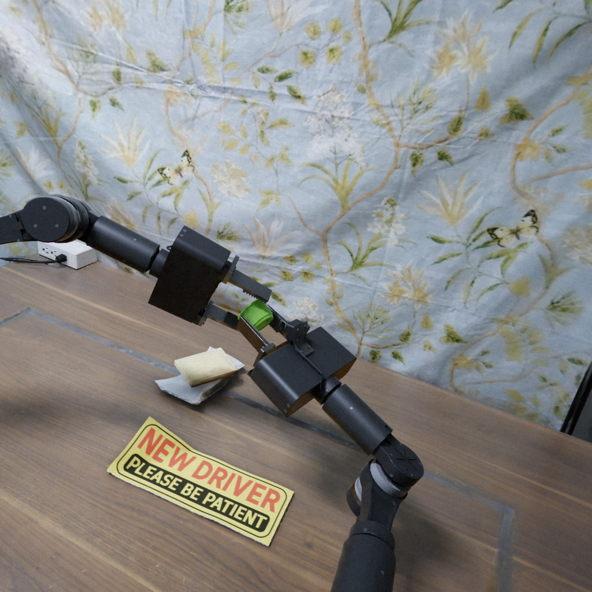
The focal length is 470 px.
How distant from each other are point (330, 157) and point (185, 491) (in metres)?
0.64

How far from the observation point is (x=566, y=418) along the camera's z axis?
96.1 centimetres

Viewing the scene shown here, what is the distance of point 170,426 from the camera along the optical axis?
81.9cm

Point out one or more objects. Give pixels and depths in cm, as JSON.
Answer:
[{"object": "white package", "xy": [176, 385], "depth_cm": 88.2}, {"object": "white power socket box", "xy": [58, 254], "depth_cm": 124.3}]

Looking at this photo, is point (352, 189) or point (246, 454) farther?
point (352, 189)

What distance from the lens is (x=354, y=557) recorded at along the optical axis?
0.48 m

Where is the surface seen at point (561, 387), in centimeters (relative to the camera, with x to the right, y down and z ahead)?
(53.6, 18.5, 95.3)

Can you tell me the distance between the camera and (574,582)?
0.67 m

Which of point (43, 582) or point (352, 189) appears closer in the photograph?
point (43, 582)

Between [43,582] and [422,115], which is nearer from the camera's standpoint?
[43,582]

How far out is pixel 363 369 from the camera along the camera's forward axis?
1.04 metres

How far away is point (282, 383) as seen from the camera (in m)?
0.61

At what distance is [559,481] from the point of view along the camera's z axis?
0.84 meters

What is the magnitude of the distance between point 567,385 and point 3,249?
1.47m

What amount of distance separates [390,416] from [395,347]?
18.1 cm

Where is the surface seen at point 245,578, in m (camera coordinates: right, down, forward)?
(-0.066, 0.368, 0.612)

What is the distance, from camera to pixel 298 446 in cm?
82.2

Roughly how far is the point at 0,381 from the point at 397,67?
90.3 cm
